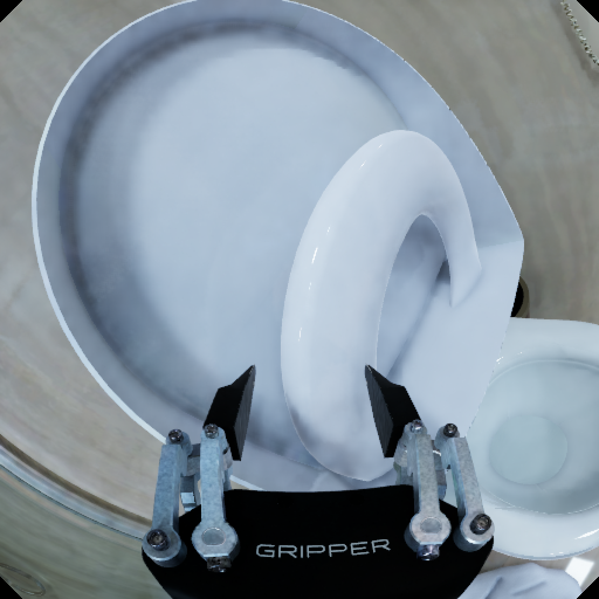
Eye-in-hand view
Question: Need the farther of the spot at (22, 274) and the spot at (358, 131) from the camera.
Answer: the spot at (22, 274)

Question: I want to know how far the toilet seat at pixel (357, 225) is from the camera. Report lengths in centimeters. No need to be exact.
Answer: About 15 centimeters from the camera.

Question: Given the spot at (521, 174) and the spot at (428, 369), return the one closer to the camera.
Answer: Should be the spot at (428, 369).

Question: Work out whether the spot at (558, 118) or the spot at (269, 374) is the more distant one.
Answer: That would be the spot at (558, 118).

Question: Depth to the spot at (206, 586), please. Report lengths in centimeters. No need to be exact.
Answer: The depth is 4 centimeters.

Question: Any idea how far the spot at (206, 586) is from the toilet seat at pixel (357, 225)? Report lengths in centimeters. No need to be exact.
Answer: Around 16 centimeters, point to point.

